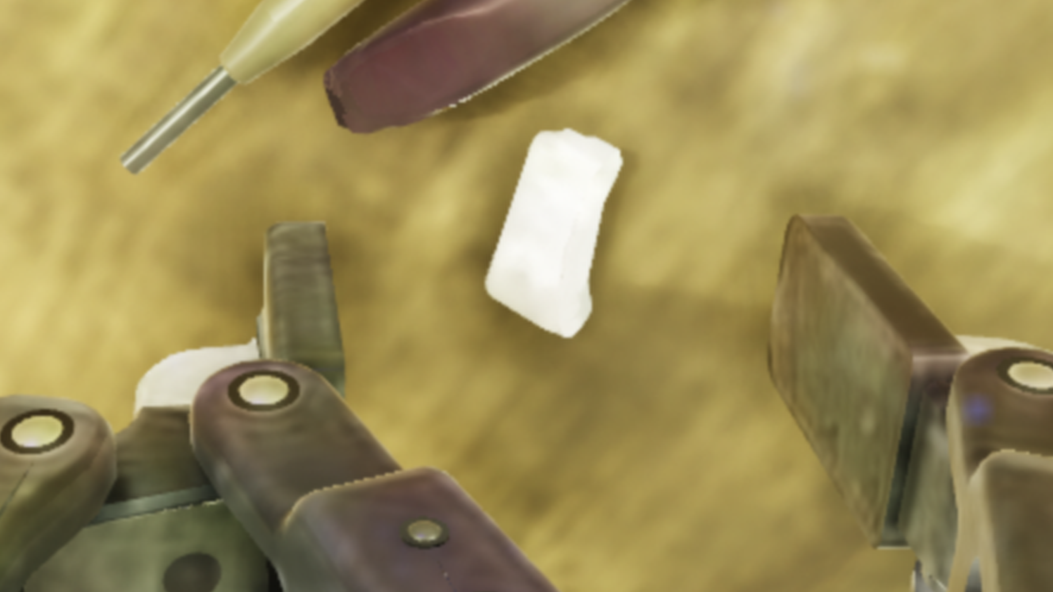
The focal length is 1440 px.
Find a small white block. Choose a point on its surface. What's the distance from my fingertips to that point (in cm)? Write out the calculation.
Where the fingertips would meet: pixel (545, 283), depth ≈ 17.1 cm
Small white block: pixel (547, 276), depth ≈ 16.6 cm
Ahead = object depth - fingertip depth = 16.6 - 17.1 = -0.5 cm
Right of the fingertips ≈ 0.0 cm
Down from the fingertips ≈ -0.1 cm
Total distance = √(ahead² + right² + down²) = √((-0.5)² + 0.0² + (-0.1)²) = 0.5 cm
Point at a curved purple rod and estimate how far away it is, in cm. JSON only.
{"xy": [505, 5], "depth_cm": 14.4}
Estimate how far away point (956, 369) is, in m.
0.13
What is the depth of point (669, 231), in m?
0.17
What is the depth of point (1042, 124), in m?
0.17
